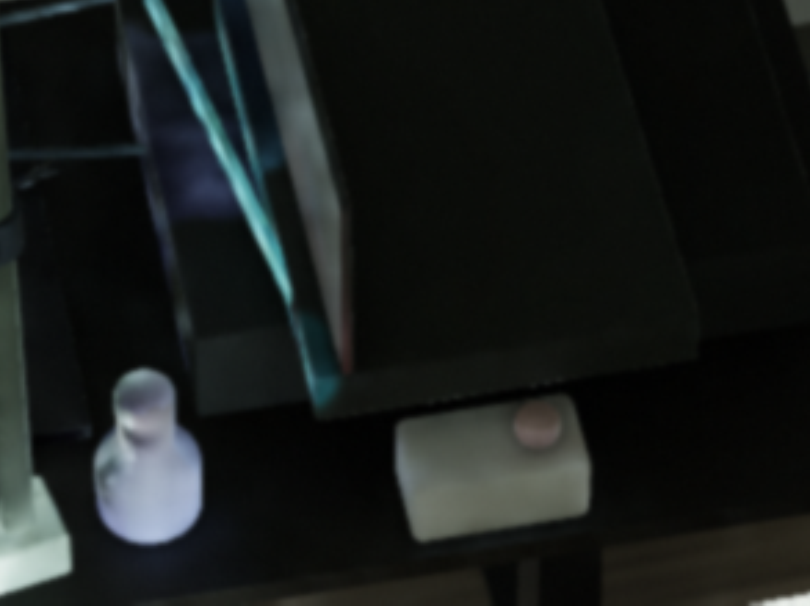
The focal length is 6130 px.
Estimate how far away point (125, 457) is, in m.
4.362
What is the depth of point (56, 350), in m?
4.511
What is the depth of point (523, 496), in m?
4.387
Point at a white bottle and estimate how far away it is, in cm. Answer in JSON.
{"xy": [131, 485], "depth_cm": 436.3}
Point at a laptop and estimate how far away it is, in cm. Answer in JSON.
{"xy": [382, 153], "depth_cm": 447.9}
